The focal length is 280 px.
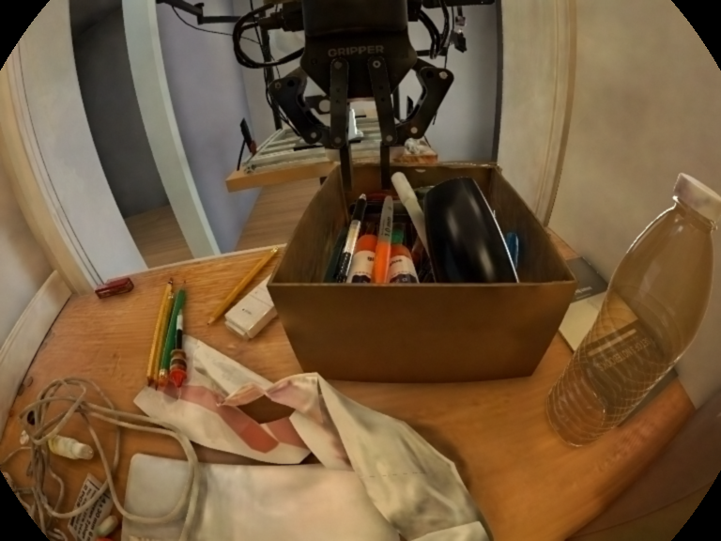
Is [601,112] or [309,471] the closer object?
[309,471]

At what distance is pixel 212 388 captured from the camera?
7.68 inches

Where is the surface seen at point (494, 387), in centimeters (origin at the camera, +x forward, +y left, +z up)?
(20.5, -11.1, -9.7)

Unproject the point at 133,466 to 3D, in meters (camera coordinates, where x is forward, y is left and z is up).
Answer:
(0.141, 0.189, -0.163)

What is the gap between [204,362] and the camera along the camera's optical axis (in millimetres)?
229

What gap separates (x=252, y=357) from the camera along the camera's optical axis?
250mm

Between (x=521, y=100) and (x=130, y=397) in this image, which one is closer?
(x=130, y=397)

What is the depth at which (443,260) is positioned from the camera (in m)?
0.208

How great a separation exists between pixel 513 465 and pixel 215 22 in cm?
129.9

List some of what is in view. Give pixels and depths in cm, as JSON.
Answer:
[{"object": "tangled whitish cables", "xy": [191, 473], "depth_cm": 13.9}, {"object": "red penknife", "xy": [111, 287], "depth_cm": 32.5}, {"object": "pen", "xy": [345, 257], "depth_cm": 23.7}, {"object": "yellow pencil", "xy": [227, 302], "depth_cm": 30.2}, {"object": "clear plastic bottle", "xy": [667, 298], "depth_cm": 7.2}, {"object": "crumpled white packet", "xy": [369, 443], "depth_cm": 14.3}]

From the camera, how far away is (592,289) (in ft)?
0.876

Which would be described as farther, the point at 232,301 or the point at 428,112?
the point at 232,301

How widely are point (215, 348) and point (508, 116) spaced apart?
556 mm

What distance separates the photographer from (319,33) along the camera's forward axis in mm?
138

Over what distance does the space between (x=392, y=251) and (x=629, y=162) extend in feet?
0.989

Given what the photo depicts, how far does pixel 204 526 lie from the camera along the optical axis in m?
0.116

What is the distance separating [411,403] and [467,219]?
0.505 ft

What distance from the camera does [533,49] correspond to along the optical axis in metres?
0.271
